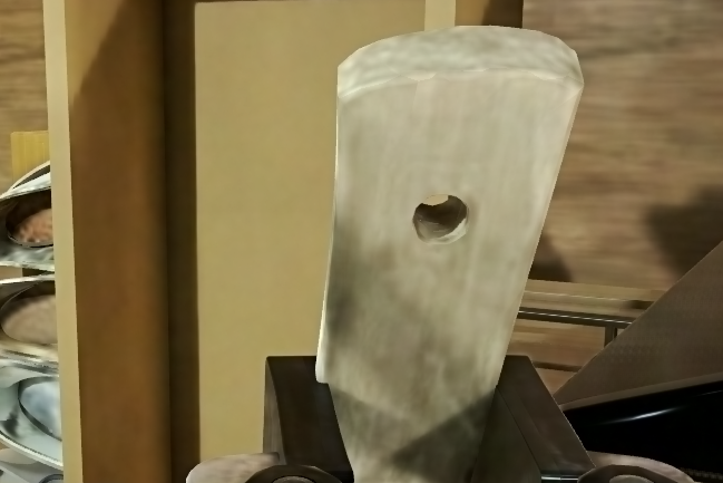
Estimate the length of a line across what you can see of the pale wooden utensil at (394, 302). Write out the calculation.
Actual size: about 2.5 cm
Endpoints: (325, 283), (511, 336)
Apparent size = sqrt((511 - 325)^2 + (336 - 283)^2) = 193 px
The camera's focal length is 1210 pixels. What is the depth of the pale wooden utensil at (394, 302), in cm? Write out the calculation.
Distance = focal length * actual size / apparent size = 1210 * 2.5 / 193 = 15.7 cm
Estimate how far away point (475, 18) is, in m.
0.440
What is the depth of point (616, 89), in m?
1.166
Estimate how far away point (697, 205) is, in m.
1.152
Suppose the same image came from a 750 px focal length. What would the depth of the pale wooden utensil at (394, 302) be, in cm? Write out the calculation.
Distance = focal length * actual size / apparent size = 750 * 2.5 / 193 = 9.7 cm
